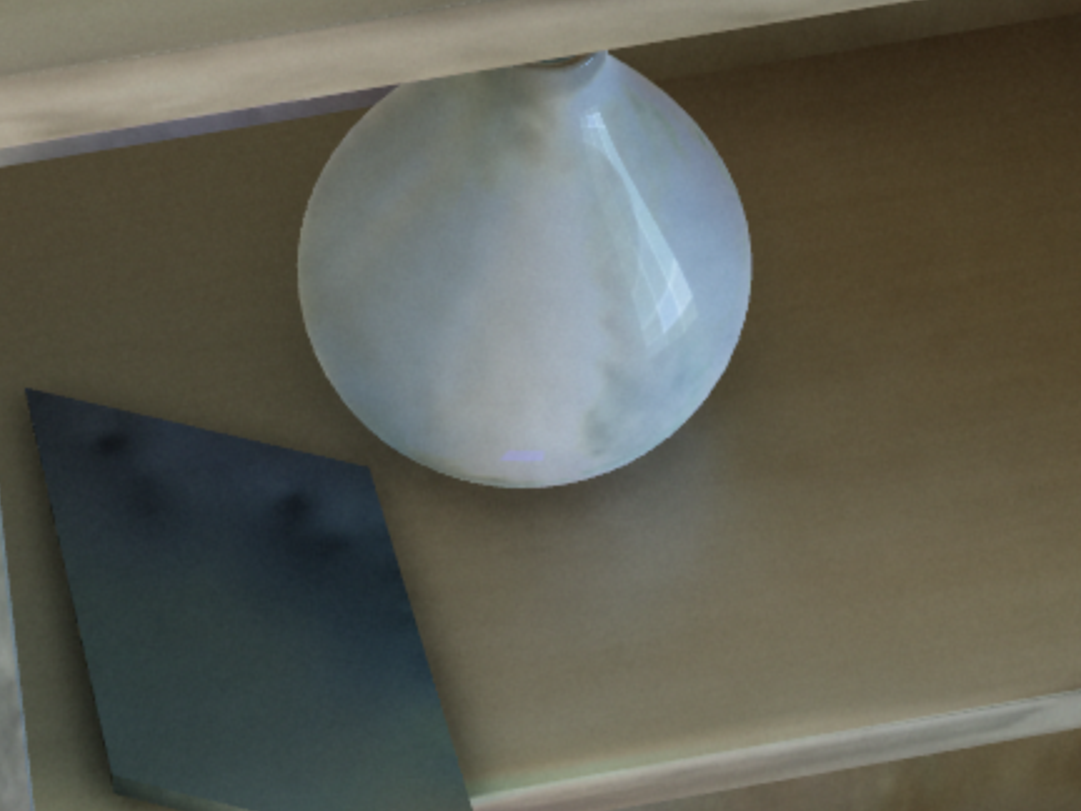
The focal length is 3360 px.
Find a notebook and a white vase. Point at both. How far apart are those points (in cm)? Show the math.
Notebook: pixel (193, 539), depth ≈ 86.3 cm
White vase: pixel (549, 284), depth ≈ 79.9 cm
Gap across the image ≈ 10.0 cm
Depth gap = 86.3 − 79.9 = 6.4 cm
Distance = √(gap across the image² + depth gap²) = √(10.0² + 6.4²) = 11.9 cm
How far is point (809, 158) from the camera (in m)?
0.93
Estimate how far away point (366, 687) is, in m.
0.83
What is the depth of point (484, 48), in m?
0.60
